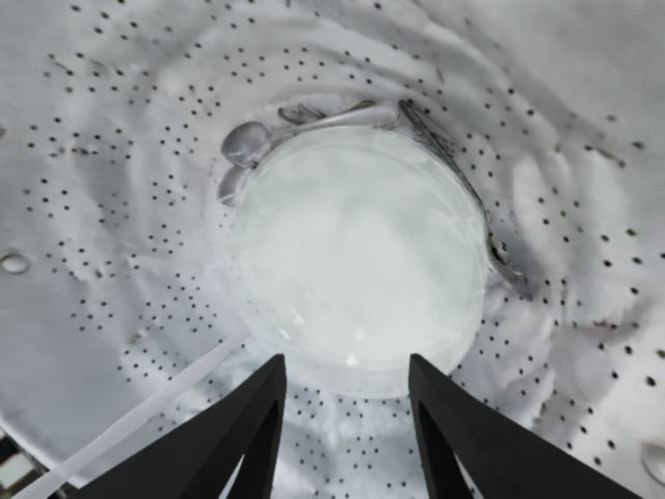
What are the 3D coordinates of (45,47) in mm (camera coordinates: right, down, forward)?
(-188, -132, 209)

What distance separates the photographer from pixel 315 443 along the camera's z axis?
0.335 m

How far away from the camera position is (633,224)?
142 millimetres

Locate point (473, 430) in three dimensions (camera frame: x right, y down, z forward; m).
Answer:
(0.027, 0.034, 0.061)

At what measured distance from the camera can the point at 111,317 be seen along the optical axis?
33.0 cm

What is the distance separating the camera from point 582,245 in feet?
0.595

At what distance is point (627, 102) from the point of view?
0.363 ft

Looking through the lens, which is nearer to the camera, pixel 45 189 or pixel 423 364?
pixel 423 364

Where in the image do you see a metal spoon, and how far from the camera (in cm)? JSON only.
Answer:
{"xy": [500, 266], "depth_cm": 22.2}

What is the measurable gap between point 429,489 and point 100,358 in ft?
1.146

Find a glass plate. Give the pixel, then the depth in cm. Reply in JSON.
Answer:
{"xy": [337, 263], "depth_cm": 29.2}

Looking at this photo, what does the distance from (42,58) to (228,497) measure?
28.6 centimetres

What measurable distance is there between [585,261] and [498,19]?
5.50 inches

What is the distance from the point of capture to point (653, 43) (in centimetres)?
8.7

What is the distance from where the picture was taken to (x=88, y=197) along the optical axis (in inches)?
11.46

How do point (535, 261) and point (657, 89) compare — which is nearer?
point (657, 89)

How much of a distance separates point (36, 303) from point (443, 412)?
1.192 ft

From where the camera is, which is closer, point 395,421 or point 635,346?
point 635,346

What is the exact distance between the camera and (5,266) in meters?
0.271
